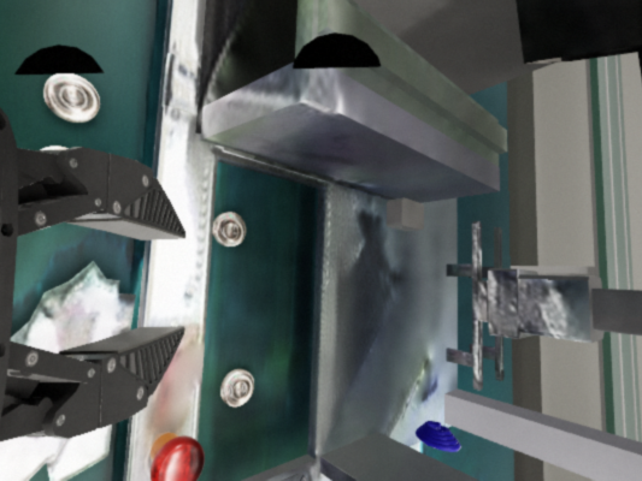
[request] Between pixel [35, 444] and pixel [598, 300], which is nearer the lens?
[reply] pixel [35, 444]
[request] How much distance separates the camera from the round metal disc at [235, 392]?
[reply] approx. 32.7 cm
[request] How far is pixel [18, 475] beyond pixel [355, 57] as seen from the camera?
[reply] approx. 17.8 cm
